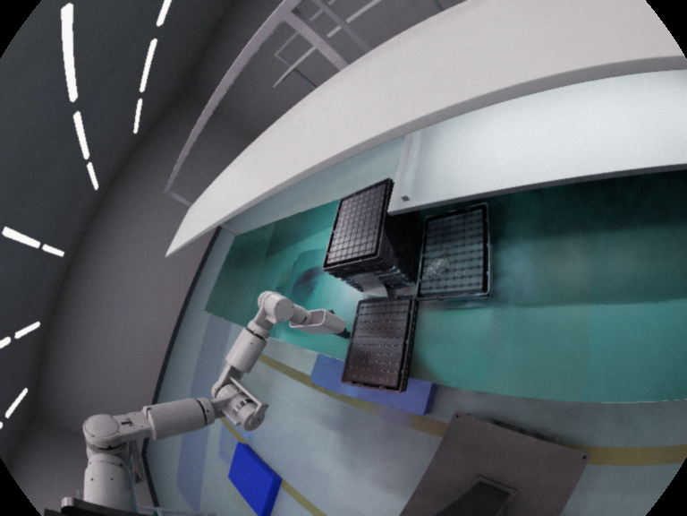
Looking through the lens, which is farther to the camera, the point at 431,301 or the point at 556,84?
the point at 431,301

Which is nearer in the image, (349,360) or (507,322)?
(507,322)

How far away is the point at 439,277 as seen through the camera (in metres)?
0.734

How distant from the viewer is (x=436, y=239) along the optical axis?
0.797 meters

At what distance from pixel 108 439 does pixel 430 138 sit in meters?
1.020

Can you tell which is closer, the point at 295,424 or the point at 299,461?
the point at 299,461

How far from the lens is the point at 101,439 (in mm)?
256

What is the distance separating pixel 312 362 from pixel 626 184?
209.4cm

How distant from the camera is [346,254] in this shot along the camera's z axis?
2.593 ft

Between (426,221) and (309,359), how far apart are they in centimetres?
156.8

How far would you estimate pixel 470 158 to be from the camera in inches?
22.54

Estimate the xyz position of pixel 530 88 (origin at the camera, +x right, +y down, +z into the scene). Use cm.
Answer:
(18.9, -17.1, 19.3)

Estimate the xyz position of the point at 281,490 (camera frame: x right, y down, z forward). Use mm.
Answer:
(-473, 1767, 1518)

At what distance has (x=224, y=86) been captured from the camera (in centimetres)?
84.2

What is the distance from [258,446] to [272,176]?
92.22 inches

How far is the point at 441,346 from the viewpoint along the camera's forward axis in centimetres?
66.6

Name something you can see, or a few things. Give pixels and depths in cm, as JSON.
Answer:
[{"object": "black tray", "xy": [468, 249], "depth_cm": 70.4}]

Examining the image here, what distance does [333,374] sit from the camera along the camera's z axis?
165.8 centimetres
